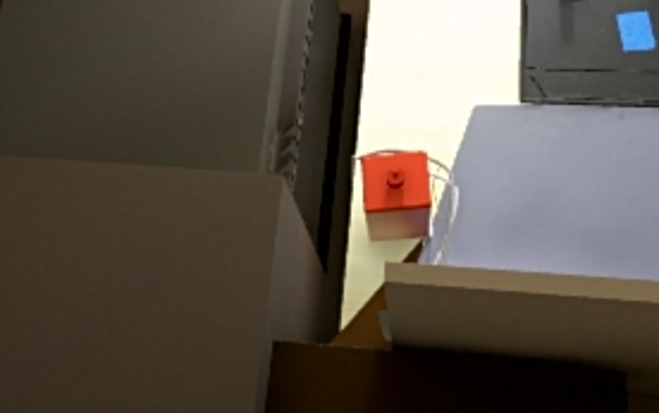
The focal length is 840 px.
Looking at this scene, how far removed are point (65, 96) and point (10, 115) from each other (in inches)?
2.63

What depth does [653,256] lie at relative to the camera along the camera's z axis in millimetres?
944

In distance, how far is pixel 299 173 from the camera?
3.853 feet

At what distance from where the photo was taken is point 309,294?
3.202 ft

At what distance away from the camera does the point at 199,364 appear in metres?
0.696

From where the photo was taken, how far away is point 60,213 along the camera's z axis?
0.744 m

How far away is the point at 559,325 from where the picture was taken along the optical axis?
1.929 feet

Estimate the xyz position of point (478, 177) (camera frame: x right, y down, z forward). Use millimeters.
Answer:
(168, -34, 985)

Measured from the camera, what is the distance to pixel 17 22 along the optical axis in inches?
37.79

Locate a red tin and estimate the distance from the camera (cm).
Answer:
[397, 185], 84.7 cm

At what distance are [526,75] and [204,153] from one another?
1.306 feet

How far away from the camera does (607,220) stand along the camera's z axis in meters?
0.959

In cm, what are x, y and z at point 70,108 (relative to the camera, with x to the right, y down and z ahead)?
(-29.3, -11.0, 92.1)
